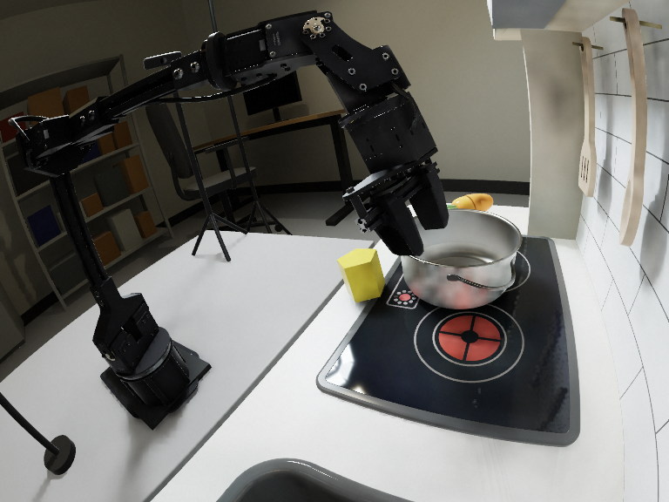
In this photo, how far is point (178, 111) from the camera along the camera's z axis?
1.965ft

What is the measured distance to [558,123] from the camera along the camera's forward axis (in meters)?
0.24

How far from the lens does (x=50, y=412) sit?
0.966 feet

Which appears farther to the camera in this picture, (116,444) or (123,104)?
(116,444)

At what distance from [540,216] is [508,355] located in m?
0.22

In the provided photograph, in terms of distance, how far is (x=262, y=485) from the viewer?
13.7 cm

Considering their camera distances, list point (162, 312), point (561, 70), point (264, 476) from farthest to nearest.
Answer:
1. point (162, 312)
2. point (561, 70)
3. point (264, 476)

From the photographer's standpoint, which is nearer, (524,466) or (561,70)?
(524,466)

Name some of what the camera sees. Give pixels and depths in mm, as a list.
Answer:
- wooden spoon [639, 138]: 93 mm
- wooden slotted spatula [587, 173]: 199 mm
- yellow block [367, 276]: 270 mm

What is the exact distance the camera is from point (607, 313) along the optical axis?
17.2 cm

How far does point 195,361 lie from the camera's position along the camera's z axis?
39.3 cm

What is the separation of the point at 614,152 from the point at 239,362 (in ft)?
1.69

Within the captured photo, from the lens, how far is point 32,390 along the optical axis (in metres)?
0.34

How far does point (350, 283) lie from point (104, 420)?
43.1 centimetres

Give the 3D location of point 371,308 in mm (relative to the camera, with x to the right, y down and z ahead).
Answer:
(34, 53, 267)

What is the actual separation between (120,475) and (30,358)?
0.57 meters

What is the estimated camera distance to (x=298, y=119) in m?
1.60

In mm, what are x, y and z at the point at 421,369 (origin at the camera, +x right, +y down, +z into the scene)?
(62, 85, 194)
